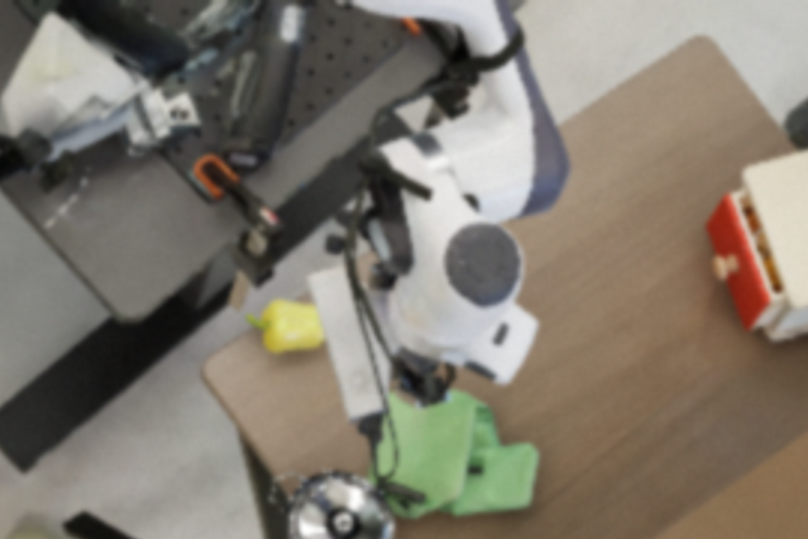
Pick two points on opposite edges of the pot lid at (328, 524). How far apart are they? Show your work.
Physical size ≈ 9.9 cm
Endpoints: (290, 524), (395, 524)
Size in pixels = 395 - 290 = 105 px
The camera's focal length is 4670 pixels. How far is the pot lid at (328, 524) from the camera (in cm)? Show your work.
Distance = focal length × physical size / size in pixels = 4670 × 9.9 / 105 = 440.3 cm
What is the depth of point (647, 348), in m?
4.55
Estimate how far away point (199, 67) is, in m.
4.52
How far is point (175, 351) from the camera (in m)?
5.19
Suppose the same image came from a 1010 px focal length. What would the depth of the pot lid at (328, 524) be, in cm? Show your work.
Distance = focal length × physical size / size in pixels = 1010 × 9.9 / 105 = 95.2 cm
